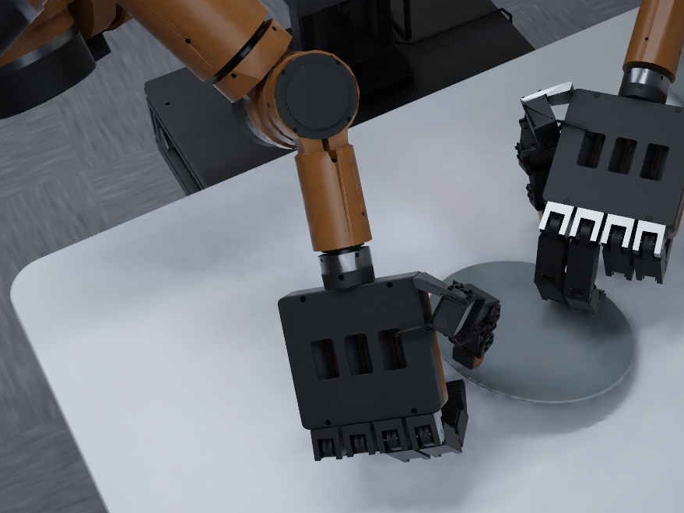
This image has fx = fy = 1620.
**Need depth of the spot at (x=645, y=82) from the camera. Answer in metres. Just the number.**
1.51

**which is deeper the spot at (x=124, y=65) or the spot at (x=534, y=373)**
spot at (x=124, y=65)

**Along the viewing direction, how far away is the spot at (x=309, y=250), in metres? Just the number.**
1.69

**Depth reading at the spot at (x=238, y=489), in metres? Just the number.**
1.49

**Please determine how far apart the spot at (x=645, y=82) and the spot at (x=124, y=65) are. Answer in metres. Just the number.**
1.69

